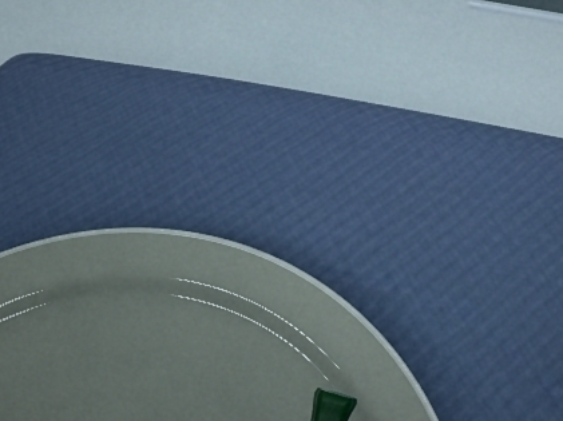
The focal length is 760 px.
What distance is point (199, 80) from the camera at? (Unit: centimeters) 30.9 cm
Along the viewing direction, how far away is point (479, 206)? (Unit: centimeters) 26.9 cm
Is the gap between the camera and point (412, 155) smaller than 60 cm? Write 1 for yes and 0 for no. 1
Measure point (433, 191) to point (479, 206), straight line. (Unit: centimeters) 1.7 cm
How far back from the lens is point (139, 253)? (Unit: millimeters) 241 mm
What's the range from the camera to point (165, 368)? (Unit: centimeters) 23.0 cm
